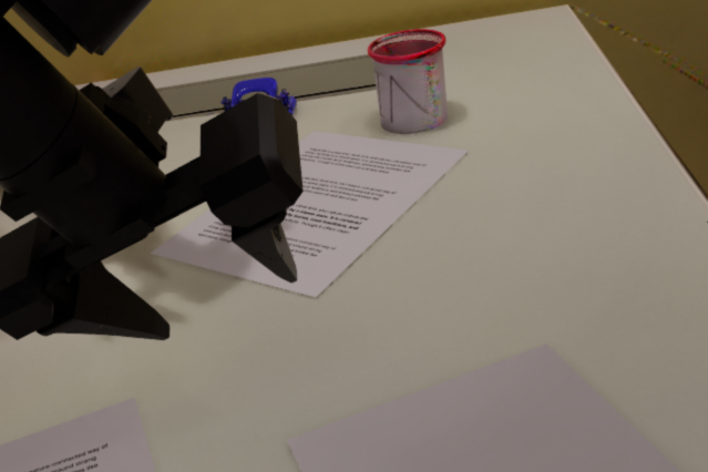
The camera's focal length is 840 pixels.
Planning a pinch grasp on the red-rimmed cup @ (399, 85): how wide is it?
Roughly 0.080 m.

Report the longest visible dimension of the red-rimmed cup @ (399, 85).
Somewhere around 0.126 m.

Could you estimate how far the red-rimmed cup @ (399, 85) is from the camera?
The red-rimmed cup @ (399, 85) sits about 0.949 m away.

